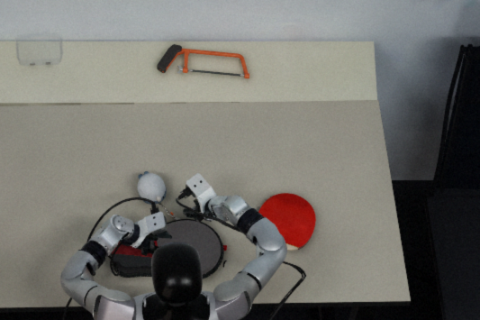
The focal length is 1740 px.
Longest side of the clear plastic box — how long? I make the clear plastic box about 0.13m.
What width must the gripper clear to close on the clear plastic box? 0.09m, roughly.
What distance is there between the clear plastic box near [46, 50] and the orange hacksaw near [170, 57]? I'd say 0.34m.
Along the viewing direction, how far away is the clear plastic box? The camera is 4.67m from the clear plastic box.
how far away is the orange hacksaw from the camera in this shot Roughly 4.70m.
